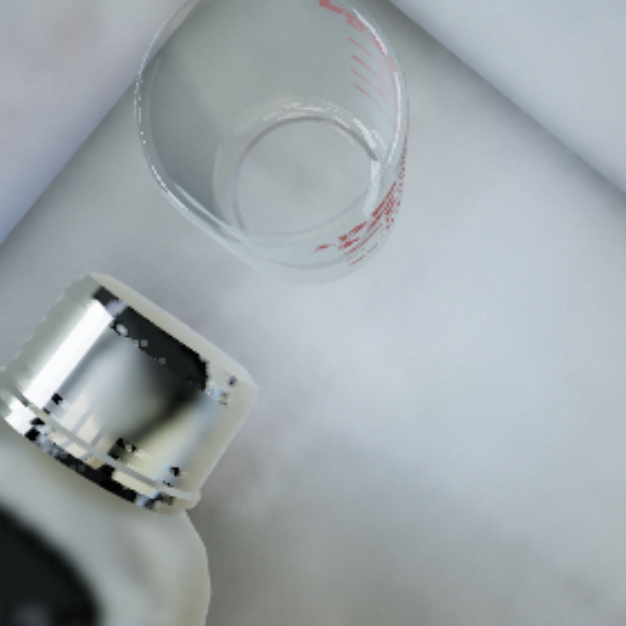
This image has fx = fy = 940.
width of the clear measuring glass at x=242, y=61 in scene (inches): 1.9
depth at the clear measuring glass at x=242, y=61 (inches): 6.8
